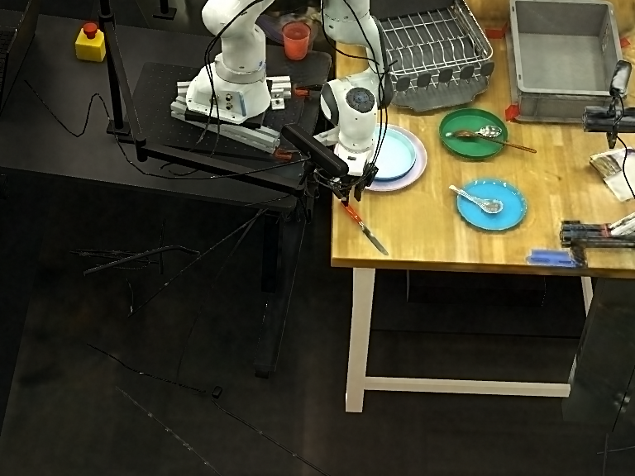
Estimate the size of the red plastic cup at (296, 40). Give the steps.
Physical span ~ 10.7 cm
Opposite edges: (296, 21), (296, 60)
Apparent span = 60 - 21 = 39 px
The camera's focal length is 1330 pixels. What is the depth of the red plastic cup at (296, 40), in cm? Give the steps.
Depth = focal length * physical span / apparent span = 1330 * 10.7 / 39 = 364.9 cm
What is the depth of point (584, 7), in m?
3.797
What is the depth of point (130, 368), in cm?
392.1
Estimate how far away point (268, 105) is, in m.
3.464
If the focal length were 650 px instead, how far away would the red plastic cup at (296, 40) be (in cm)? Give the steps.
Depth = focal length * physical span / apparent span = 650 * 10.7 / 39 = 178.3 cm
